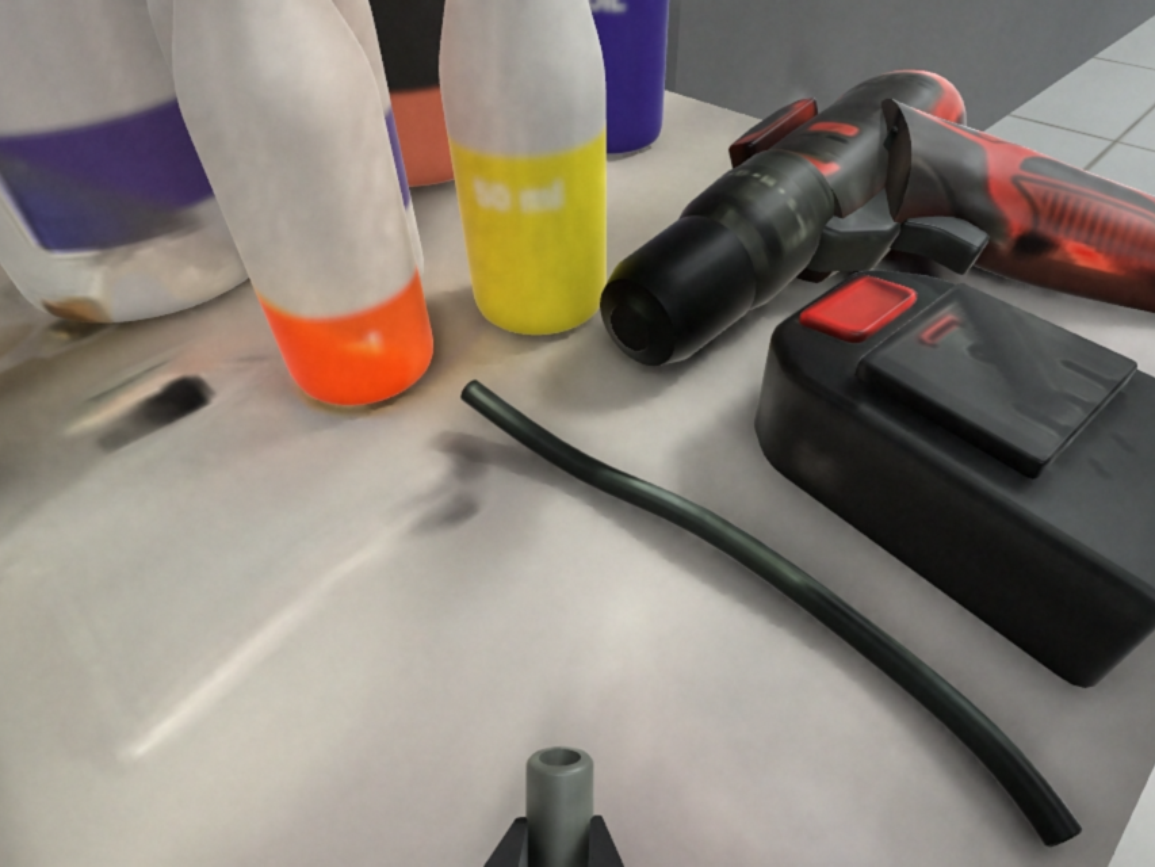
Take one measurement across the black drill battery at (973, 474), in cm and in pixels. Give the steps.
True size: about 7.4 cm
Edge pixels: (917, 574), (1059, 326)
Size in the image = sqrt((1059 - 917)^2 + (574 - 326)^2) = 286 px
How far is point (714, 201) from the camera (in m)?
0.232
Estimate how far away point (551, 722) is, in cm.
15.2
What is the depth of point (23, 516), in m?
0.195
